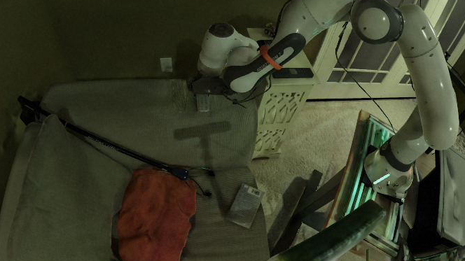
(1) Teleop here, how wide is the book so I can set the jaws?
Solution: 106 millimeters
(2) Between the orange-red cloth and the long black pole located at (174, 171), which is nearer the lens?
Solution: The orange-red cloth
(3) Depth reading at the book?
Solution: 900 millimeters
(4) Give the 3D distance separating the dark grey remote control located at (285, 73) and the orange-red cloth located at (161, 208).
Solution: 737 millimeters
